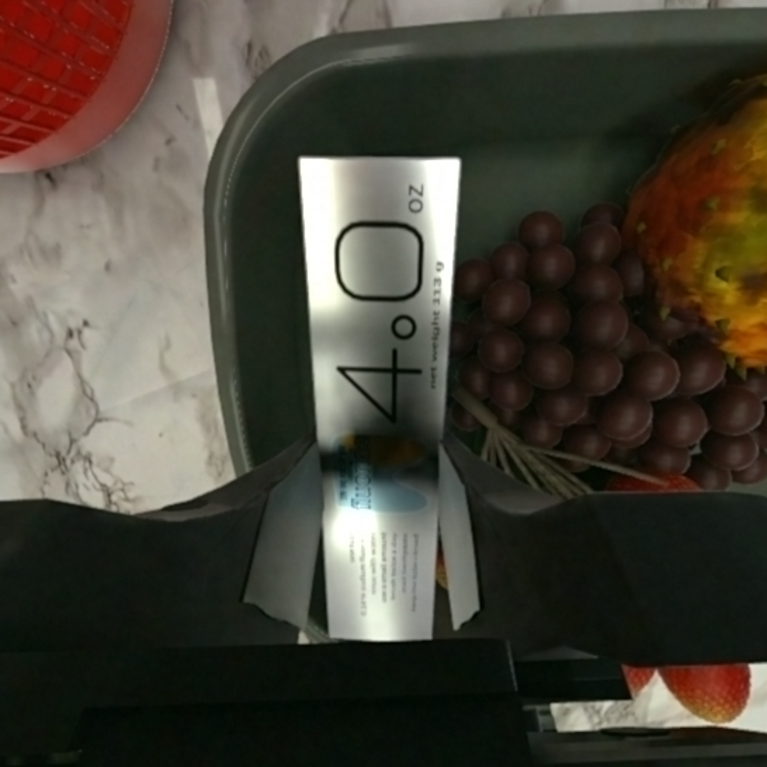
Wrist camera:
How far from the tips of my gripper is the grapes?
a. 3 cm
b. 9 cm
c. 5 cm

b.

